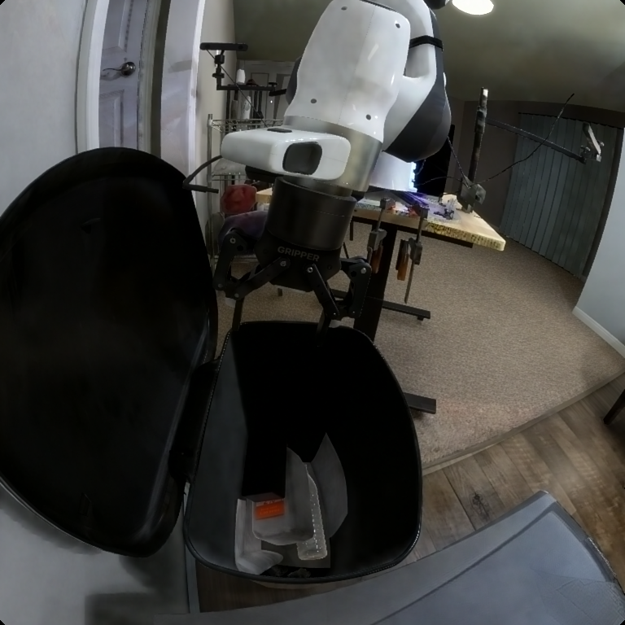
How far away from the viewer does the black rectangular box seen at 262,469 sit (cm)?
52
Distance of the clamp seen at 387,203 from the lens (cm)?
63
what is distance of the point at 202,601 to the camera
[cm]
48
